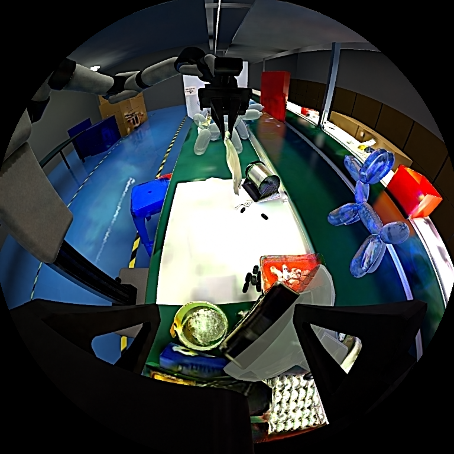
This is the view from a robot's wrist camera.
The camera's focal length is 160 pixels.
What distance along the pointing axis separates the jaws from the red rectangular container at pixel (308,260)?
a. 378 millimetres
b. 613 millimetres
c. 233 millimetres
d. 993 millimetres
c
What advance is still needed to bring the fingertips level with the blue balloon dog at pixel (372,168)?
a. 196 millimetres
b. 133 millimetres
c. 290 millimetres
b
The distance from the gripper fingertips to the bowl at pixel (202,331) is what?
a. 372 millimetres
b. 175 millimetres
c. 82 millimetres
b
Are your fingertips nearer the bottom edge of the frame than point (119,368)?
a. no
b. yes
a
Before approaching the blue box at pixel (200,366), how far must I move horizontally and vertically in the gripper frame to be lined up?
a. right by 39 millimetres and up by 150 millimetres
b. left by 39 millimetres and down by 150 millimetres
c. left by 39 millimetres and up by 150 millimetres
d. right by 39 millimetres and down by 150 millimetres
b
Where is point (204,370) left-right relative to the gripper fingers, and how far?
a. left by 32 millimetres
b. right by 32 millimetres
a
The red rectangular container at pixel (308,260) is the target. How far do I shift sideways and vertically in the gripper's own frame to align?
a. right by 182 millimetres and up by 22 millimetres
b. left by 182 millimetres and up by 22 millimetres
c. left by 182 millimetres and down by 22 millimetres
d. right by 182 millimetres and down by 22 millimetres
d
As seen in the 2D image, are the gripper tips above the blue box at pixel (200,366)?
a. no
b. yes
b
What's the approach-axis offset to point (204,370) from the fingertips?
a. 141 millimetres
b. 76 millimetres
b
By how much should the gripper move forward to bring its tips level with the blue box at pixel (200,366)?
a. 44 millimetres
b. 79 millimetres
b
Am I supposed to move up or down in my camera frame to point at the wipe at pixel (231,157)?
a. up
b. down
a
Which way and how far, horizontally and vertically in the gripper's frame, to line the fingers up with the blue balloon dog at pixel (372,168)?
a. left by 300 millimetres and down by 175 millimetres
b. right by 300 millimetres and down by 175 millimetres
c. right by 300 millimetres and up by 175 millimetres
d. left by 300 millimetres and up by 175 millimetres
c
